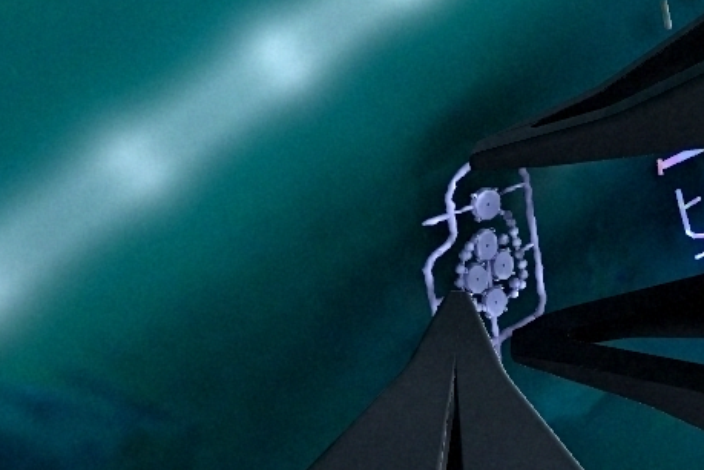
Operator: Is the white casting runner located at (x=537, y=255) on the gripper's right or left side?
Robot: right
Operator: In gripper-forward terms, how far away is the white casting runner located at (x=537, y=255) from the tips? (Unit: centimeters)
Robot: about 3.1 centimetres
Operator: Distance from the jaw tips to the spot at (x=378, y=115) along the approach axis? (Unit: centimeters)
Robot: about 3.9 centimetres
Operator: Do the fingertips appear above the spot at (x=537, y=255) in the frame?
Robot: no
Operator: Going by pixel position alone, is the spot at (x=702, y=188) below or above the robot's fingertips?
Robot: above
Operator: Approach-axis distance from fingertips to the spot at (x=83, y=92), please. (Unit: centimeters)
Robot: about 1.0 centimetres
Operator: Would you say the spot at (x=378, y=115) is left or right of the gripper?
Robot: left
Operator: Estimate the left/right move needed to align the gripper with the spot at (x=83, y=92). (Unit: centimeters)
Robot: 7.5 centimetres to the left
